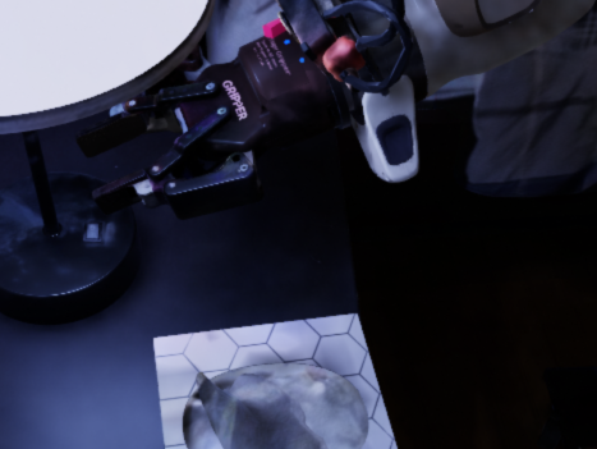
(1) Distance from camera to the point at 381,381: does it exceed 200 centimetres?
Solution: No
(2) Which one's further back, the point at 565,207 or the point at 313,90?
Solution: The point at 565,207
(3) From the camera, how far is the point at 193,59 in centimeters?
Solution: 60.5 centimetres
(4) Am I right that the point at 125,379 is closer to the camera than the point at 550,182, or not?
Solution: Yes
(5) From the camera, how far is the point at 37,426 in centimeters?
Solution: 54.8 centimetres
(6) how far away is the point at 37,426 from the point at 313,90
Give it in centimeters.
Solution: 27.7 centimetres
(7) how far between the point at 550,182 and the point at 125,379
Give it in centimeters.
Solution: 72.1 centimetres
